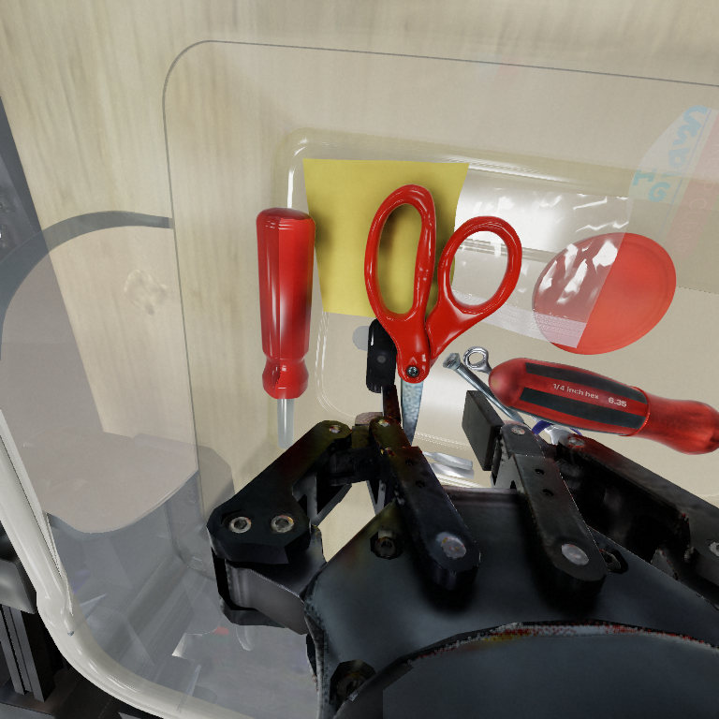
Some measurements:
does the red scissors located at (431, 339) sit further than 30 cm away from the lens no
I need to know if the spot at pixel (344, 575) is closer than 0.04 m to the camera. no
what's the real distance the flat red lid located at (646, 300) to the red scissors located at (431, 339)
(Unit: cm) about 10.1 cm
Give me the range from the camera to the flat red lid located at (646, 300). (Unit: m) about 0.155 m
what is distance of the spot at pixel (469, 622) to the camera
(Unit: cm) about 6.1 cm
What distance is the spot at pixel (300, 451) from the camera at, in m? about 0.105 m
